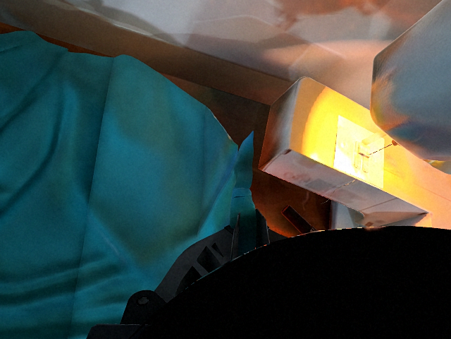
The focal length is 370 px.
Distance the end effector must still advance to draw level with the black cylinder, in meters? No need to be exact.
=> around 0.20 metres
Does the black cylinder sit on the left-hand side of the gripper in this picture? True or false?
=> false
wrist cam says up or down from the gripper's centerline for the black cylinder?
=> down
